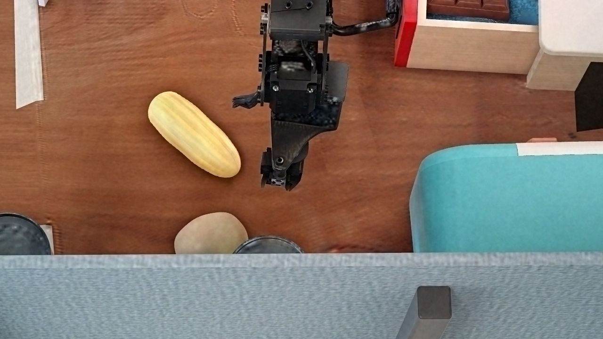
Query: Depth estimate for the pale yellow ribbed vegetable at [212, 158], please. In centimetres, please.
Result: 125 centimeters
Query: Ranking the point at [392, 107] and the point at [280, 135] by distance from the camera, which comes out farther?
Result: the point at [392, 107]
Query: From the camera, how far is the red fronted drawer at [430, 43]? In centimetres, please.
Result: 126 centimeters
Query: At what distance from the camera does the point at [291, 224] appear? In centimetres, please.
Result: 127 centimeters
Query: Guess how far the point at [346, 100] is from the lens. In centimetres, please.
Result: 130 centimeters
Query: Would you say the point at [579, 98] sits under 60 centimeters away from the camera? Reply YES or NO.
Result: NO
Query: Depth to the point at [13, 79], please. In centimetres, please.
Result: 130 centimeters
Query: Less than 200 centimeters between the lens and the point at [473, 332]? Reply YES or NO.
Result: YES
